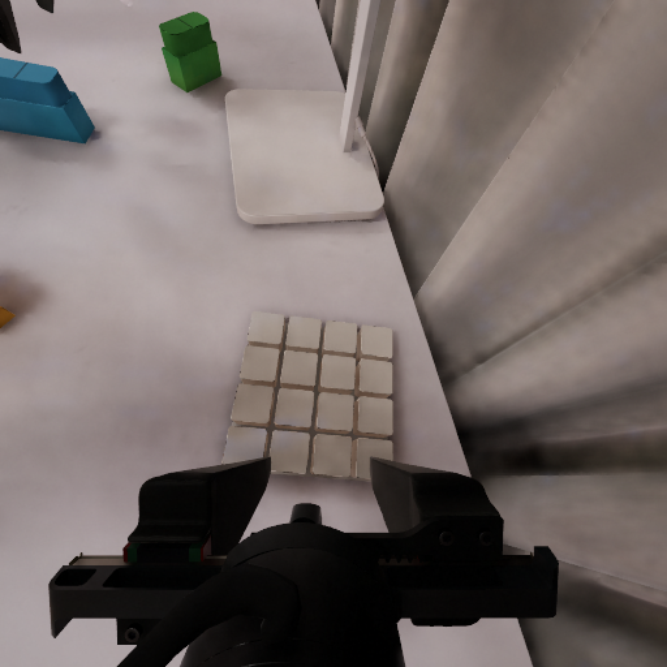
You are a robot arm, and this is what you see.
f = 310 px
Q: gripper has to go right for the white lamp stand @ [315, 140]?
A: no
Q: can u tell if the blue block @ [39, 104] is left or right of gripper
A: left
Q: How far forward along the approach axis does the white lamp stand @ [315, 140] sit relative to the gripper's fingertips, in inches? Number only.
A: 7.6
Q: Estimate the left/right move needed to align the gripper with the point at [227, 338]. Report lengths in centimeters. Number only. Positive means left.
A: +8.6
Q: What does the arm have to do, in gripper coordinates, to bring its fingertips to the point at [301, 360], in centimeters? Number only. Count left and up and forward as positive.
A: [+1.7, +5.5, +6.1]
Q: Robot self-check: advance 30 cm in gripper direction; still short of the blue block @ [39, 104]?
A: no
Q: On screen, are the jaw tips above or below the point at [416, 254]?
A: below
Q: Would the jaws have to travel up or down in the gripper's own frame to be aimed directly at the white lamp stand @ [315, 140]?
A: up
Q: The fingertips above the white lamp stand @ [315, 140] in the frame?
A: no
